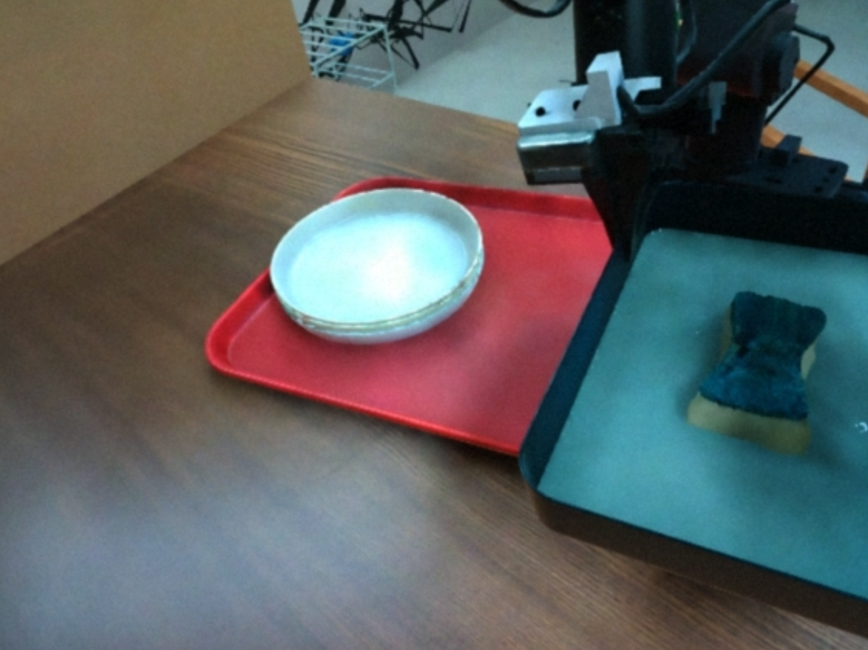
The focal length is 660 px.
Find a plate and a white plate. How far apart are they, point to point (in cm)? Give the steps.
Plate: pixel (382, 334), depth ≈ 51.5 cm
White plate: pixel (431, 252), depth ≈ 58.9 cm
Gap across the image ≈ 8.4 cm
Depth gap = 58.9 − 51.5 = 7.4 cm
Straight-line distance = √(gap across the image² + depth gap²) = √(8.4² + 7.4²) = 11.2 cm
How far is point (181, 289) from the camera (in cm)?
64.0
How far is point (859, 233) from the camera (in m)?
0.407
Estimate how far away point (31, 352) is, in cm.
60.1
